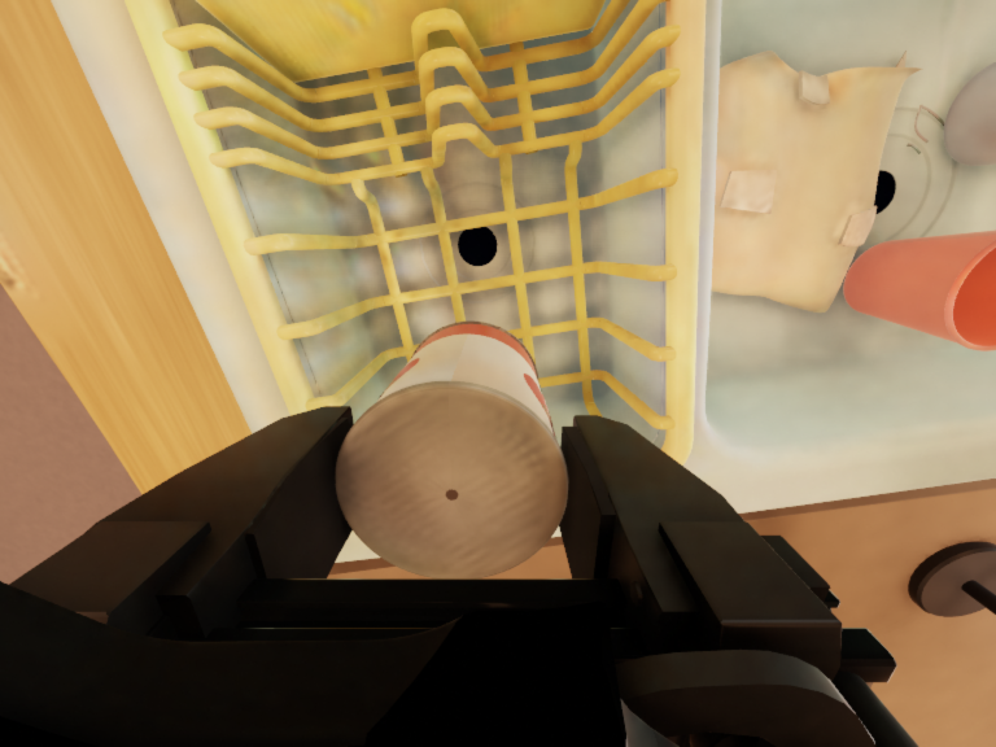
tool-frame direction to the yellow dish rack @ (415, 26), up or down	Up.
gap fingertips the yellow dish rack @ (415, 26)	4 inches.
